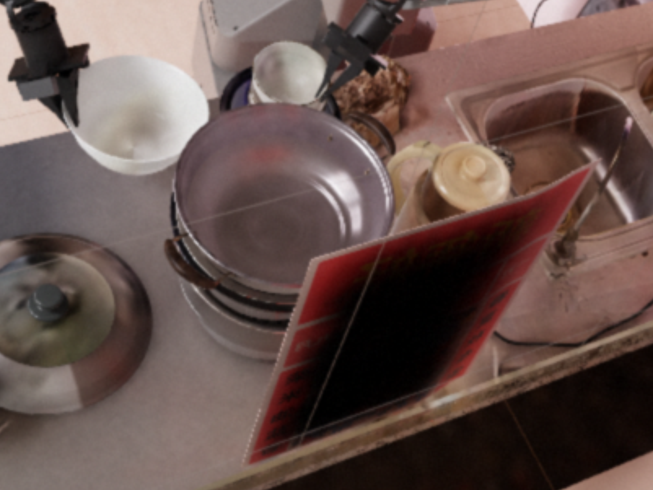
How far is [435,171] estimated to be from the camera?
5.773ft

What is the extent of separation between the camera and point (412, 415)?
1.765m

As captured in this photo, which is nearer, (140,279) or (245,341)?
(245,341)

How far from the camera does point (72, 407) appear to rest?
1.736 meters

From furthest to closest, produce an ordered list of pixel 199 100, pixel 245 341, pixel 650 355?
pixel 650 355 > pixel 199 100 > pixel 245 341

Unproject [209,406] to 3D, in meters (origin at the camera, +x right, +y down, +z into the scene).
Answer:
(-0.158, 0.219, 1.776)

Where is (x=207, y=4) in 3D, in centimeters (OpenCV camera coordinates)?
(-25.3, -51.6, 279.3)

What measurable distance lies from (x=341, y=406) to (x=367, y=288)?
32.1 cm

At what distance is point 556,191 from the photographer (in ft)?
4.393

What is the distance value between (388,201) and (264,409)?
0.328 m

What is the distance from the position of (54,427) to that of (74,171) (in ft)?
1.329

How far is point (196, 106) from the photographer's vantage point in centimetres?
186.4

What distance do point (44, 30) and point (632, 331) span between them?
936 mm

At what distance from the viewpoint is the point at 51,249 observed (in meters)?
1.822

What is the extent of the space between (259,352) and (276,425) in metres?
0.232

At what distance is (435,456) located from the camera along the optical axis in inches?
105.04

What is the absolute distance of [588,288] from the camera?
1991mm

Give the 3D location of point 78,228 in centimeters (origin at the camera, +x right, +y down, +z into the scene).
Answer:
(-35.3, -2.3, 188.4)

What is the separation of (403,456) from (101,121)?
43.12 inches

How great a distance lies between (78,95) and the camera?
1844 millimetres

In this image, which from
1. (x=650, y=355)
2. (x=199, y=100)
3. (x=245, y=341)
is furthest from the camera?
(x=650, y=355)

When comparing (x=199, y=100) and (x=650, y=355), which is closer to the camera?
(x=199, y=100)
